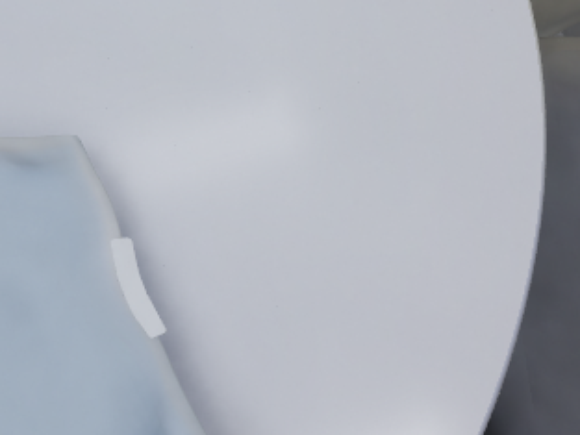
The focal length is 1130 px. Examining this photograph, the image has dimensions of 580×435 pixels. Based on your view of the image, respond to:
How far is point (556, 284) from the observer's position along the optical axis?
0.64 m

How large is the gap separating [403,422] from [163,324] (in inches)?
3.23

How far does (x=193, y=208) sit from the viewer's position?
15.27 inches

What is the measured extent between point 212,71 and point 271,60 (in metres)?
0.02

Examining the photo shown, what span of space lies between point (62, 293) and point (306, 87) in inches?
5.23

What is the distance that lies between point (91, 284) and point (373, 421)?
9.8 cm

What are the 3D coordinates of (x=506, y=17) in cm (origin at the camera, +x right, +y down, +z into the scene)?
(8.8, -8.1, 46.2)

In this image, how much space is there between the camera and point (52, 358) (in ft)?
1.08

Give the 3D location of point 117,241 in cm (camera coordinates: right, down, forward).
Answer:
(-5.6, 0.8, 36.4)

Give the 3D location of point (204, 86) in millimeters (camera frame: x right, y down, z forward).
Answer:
(-32, -49, 419)

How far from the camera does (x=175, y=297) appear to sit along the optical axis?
36.7 centimetres

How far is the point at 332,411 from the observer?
13.84 inches

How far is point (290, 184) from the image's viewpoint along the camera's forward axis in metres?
0.40

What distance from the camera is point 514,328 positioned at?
37.8 cm

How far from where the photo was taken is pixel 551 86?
0.73 meters

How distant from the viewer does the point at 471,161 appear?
16.38 inches
